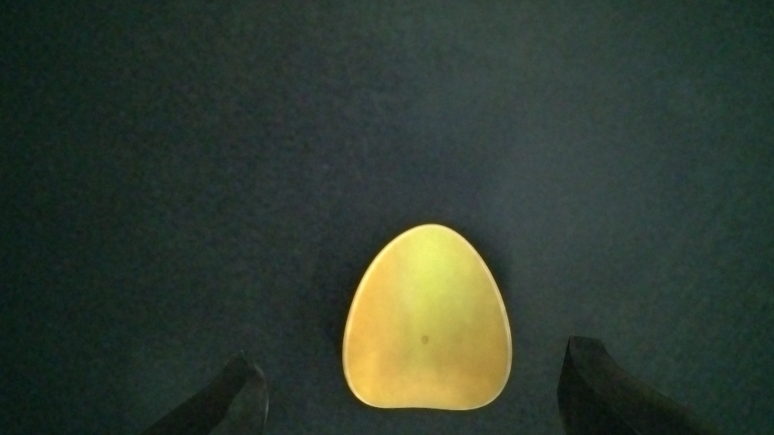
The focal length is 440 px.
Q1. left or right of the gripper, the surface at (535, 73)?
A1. right

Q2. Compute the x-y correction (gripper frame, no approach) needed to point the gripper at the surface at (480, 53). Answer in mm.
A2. right by 13 mm, then up by 59 mm

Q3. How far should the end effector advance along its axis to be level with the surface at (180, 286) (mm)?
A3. 22 mm

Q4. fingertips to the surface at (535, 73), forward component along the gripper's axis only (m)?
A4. 0.022 m

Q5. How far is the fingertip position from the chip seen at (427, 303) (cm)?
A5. 1.7 cm

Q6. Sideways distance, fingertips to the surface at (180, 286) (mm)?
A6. left by 53 mm

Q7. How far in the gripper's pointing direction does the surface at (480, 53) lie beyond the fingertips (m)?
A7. 0.022 m

